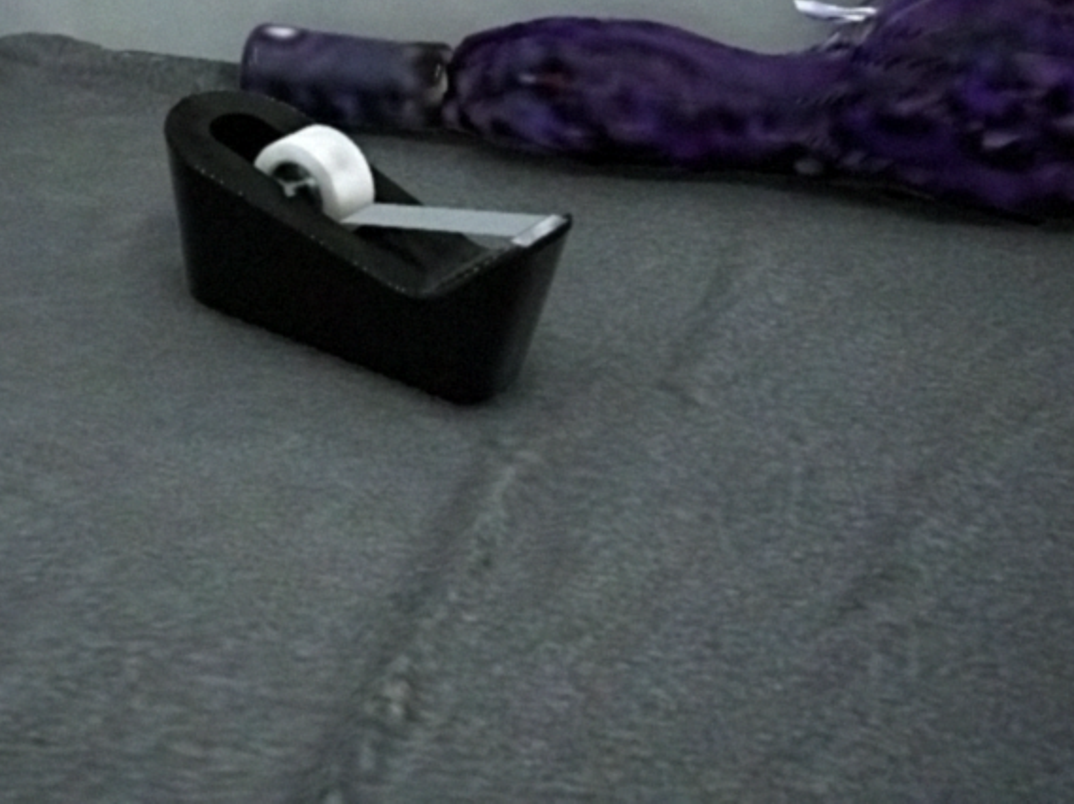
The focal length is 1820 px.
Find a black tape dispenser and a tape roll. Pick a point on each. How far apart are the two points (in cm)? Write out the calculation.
Black tape dispenser: at (350, 293), depth ~ 62.4 cm
Tape roll: at (336, 161), depth ~ 63.5 cm
Gap across the image ~ 4.6 cm
Depth gap = 63.5 - 62.4 = 1.1 cm
Distance = sqrt(gap across the image**2 + depth gap**2) = sqrt(4.6**2 + 1.1**2) = 4.7 cm
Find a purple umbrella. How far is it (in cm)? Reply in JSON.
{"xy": [901, 82], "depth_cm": 74.1}
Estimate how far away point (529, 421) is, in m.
0.62
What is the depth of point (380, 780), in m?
0.47
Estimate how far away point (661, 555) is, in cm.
55.8
